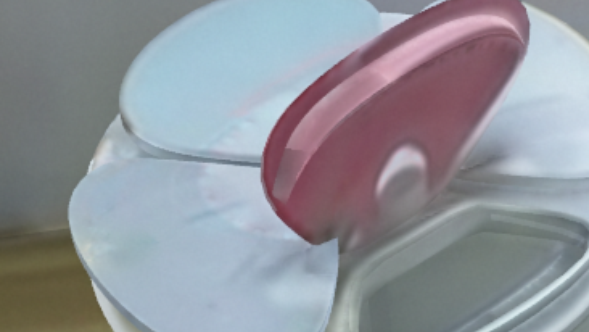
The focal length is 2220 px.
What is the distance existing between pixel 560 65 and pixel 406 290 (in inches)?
2.72

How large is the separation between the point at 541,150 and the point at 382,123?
1.98 inches

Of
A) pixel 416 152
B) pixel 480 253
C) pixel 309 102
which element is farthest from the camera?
pixel 480 253

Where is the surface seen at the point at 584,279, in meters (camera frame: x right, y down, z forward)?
(0.068, 0.027, 0.517)

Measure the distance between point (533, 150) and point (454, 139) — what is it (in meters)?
0.023

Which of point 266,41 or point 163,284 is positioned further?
point 266,41

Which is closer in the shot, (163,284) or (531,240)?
(163,284)

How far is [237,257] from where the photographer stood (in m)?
0.510

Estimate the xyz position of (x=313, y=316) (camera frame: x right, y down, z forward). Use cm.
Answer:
(0.4, 3.4, 49.5)

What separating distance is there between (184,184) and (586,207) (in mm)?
97

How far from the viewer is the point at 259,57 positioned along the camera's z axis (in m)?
0.561

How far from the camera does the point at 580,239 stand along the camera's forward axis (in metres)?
0.529

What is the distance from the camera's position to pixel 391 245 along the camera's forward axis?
0.527 metres

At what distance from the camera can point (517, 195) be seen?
1.765 feet

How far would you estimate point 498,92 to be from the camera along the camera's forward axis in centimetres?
52.1

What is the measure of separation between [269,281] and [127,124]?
0.207ft

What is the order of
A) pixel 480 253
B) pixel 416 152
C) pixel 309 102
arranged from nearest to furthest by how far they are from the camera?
pixel 309 102 → pixel 416 152 → pixel 480 253

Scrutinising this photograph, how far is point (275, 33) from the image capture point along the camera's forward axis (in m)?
0.567

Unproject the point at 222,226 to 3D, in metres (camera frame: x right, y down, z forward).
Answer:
(-0.017, 0.014, 0.518)

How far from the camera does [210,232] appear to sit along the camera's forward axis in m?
0.516

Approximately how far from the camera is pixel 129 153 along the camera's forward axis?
0.554 m

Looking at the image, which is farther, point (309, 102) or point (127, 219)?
point (127, 219)
